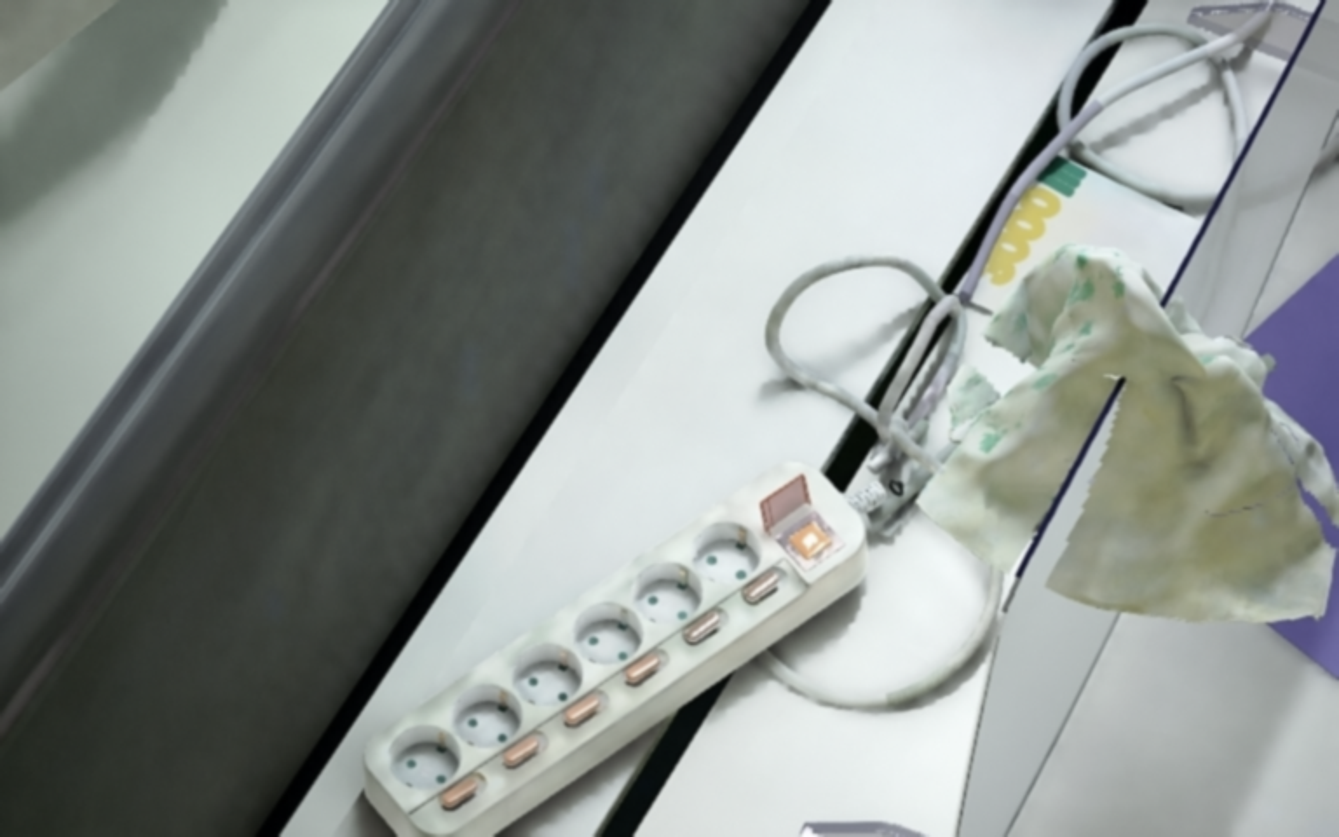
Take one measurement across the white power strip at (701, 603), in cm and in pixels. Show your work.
Physical size ≈ 34.8 cm
Endpoints: (383, 818), (880, 483)
Apparent size = √((880 - 383)² + (818 - 483)²) = 599 px
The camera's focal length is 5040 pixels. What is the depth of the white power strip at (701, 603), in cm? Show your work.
Depth = focal length × physical size / apparent size = 5040 × 34.8 / 599 = 292.8 cm
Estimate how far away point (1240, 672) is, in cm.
282.4
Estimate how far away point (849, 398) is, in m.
2.916
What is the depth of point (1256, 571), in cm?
248.9
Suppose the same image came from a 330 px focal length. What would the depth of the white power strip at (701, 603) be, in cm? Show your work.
Depth = focal length × physical size / apparent size = 330 × 34.8 / 599 = 19.2 cm
